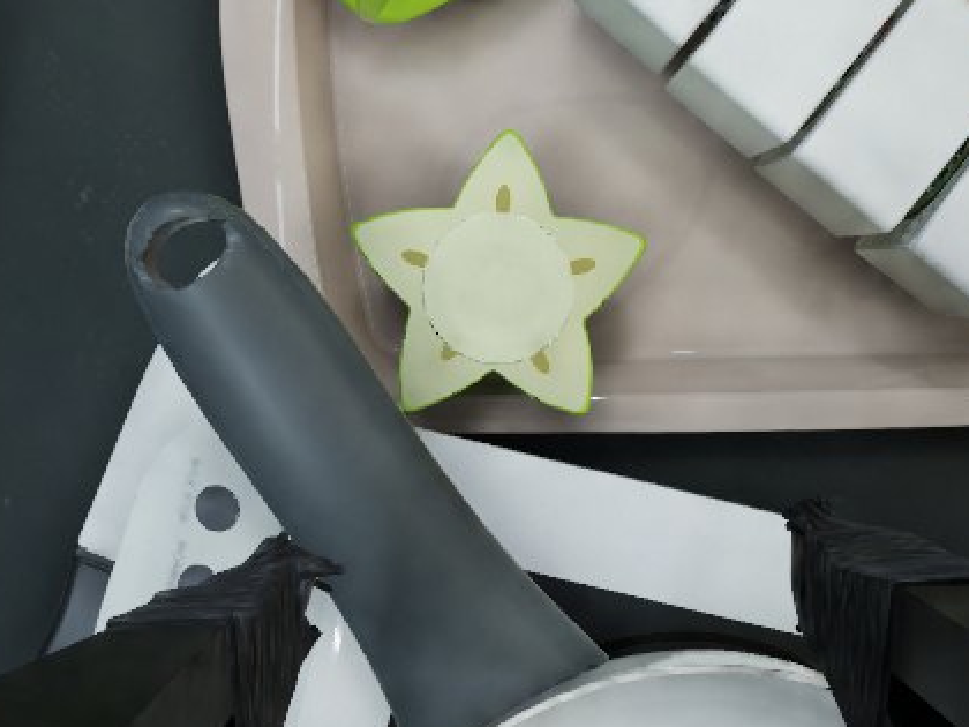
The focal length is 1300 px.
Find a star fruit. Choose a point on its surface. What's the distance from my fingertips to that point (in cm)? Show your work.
Where the fingertips would meet: pixel (562, 551), depth ≈ 15.1 cm
Star fruit: pixel (506, 296), depth ≈ 21.9 cm
Ahead = object depth − fingertip depth = 21.9 − 15.1 = 6.8 cm
Right of the fingertips ≈ -0.9 cm
Down from the fingertips ≈ -3.4 cm
Total distance = √(ahead² + right² + down²) = √(6.8² + (-0.9)² + (-3.4)²) = 7.7 cm
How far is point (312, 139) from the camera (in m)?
0.238
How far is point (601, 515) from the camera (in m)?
0.222
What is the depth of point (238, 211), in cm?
18.0
